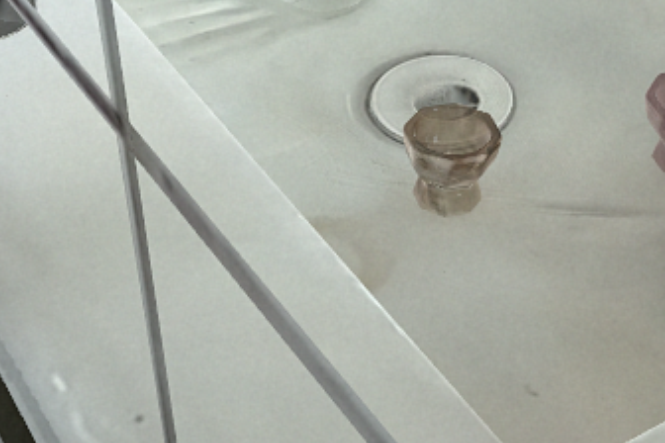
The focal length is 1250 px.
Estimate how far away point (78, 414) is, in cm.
25.7
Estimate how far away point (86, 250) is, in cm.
30.6
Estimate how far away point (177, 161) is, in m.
0.331
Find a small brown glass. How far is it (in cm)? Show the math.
Location: (456, 141)
Edges: (448, 104), (463, 211)
Span in the image = sqrt((463 - 448)**2 + (211 - 104)**2) = 108 px
True span ~ 4.1 cm
Depth = focal length * true span / span in the image = 1250 * 4.1 / 108 = 47.5 cm
